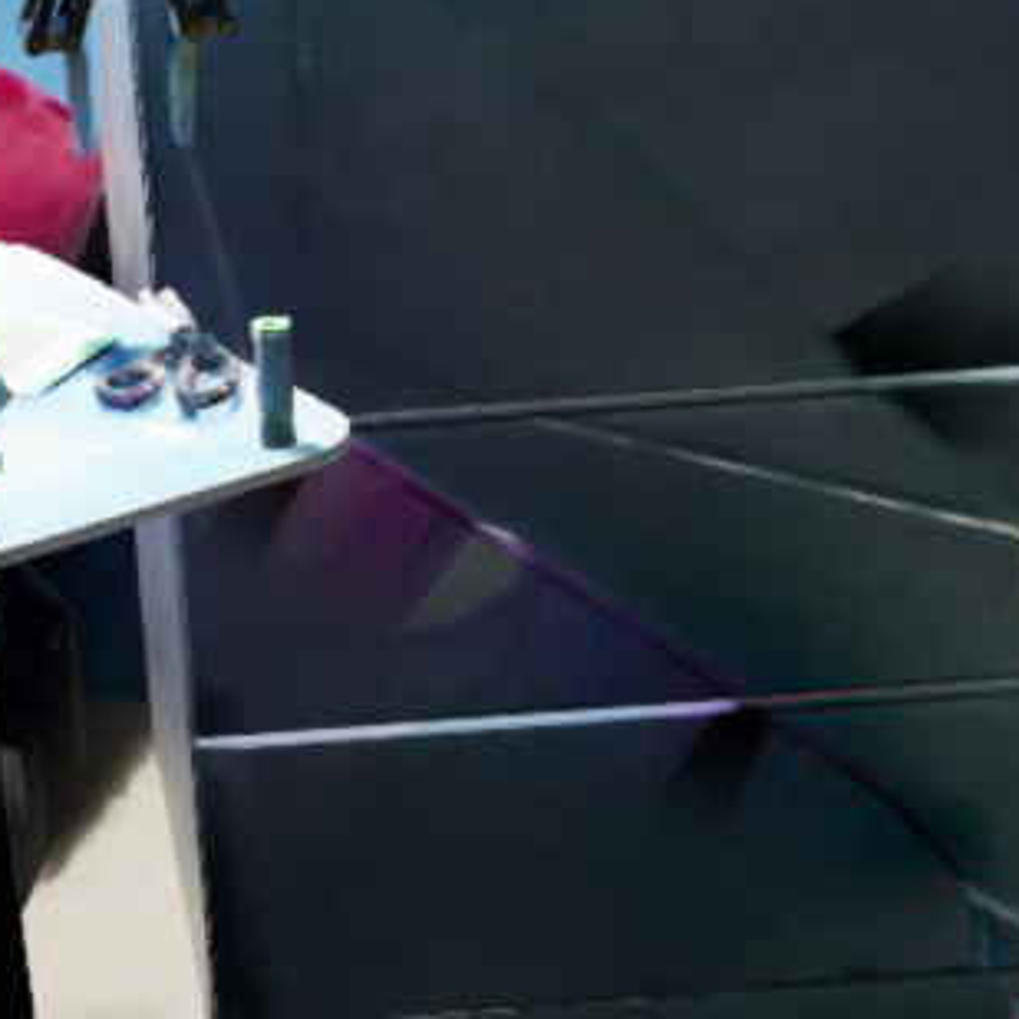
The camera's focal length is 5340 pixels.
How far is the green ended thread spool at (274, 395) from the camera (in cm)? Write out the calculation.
Real size ~ 7.3 cm
Endpoints: (269, 316), (279, 451)
Apparent size = sqrt((279 - 269)**2 + (451 - 316)**2) = 135 px
Depth = focal length * real size / apparent size = 5340 * 7.3 / 135 = 288.8 cm
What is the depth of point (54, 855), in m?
3.592
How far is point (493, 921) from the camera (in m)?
3.233
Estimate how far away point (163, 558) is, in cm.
329.6
